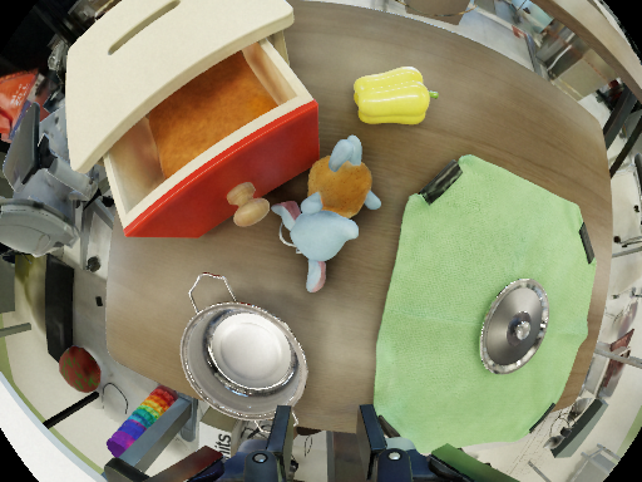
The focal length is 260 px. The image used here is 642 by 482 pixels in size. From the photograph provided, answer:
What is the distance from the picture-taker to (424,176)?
20.0 cm

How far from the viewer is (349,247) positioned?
19.8 centimetres

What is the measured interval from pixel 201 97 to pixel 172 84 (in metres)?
0.057

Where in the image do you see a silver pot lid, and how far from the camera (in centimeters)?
(508,319), 18.4 centimeters

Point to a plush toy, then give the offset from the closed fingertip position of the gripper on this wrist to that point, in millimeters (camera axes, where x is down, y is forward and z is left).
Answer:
[342, 190], offset (-126, 56, -12)

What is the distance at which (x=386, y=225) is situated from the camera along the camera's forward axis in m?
0.198

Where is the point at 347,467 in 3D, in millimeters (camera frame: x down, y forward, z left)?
(369, 300, -44)

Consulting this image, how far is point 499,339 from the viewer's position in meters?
0.184

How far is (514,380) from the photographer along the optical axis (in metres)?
0.187

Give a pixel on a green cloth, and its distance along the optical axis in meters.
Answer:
(498, 225), 0.195 meters

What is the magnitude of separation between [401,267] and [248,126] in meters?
0.150

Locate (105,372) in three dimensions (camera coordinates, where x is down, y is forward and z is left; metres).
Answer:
(0.679, 0.866, 1.114)

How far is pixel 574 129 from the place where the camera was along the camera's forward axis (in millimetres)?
202

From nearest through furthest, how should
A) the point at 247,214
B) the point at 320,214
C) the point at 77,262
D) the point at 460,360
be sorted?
1. the point at 247,214
2. the point at 320,214
3. the point at 460,360
4. the point at 77,262

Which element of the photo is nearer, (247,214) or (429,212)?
(247,214)

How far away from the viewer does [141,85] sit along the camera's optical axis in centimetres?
9.1

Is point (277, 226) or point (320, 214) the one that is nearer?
point (320, 214)

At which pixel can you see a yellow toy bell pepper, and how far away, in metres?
[400, 99], 0.163 metres

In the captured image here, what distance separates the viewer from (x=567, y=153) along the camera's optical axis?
0.200m

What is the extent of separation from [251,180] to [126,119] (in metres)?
0.082

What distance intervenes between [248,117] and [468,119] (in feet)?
0.663
